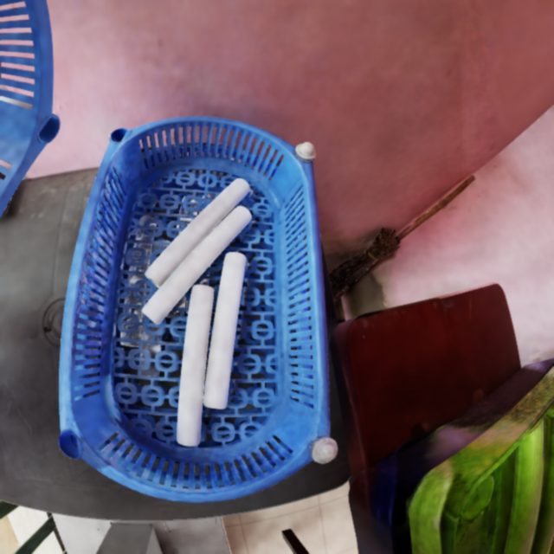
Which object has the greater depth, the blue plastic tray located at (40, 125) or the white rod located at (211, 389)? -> the white rod
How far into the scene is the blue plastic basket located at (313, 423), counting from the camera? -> approx. 19.0 centimeters
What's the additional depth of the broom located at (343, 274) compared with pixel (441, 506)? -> approx. 73.6 centimeters
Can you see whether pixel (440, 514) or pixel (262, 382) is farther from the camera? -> pixel (262, 382)
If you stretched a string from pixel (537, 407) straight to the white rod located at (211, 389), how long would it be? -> approx. 33.0 centimeters
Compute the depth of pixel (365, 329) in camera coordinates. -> approx. 28.0 centimeters
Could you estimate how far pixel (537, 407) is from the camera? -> approx. 17.3 centimeters
